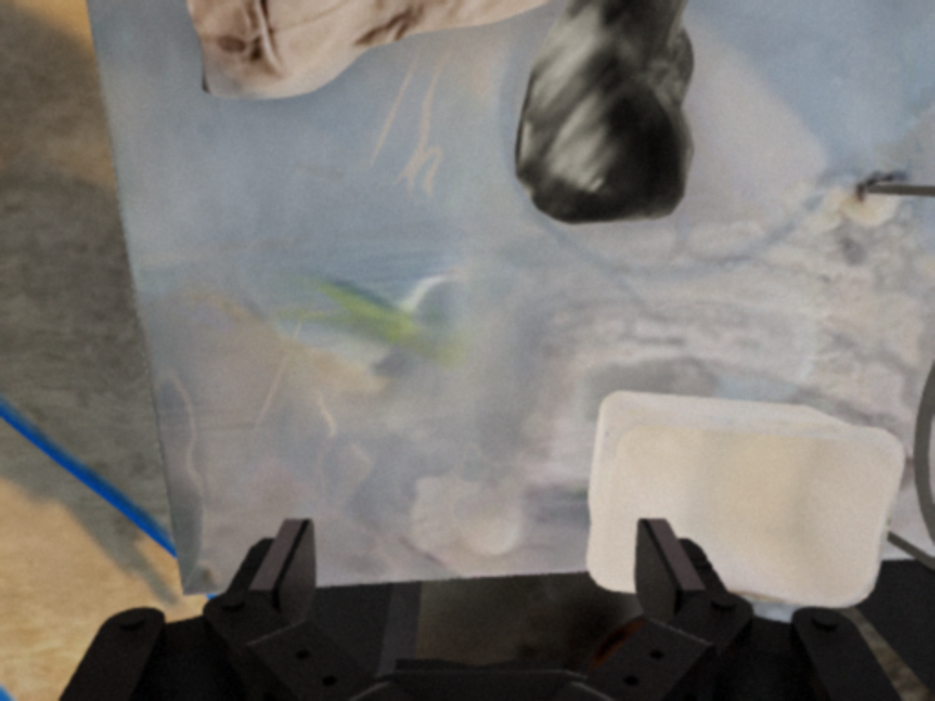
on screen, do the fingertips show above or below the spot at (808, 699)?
Above

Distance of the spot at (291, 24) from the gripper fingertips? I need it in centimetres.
Approx. 23 cm

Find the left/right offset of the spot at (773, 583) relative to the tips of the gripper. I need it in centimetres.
Right 14 cm

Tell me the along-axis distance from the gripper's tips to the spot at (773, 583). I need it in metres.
Approx. 0.12 m

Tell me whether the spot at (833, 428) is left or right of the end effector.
Right

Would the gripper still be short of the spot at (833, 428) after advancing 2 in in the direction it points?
Yep

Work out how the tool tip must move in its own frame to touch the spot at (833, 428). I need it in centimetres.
Right 15 cm, down 1 cm, forward 12 cm

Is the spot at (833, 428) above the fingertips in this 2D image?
Yep

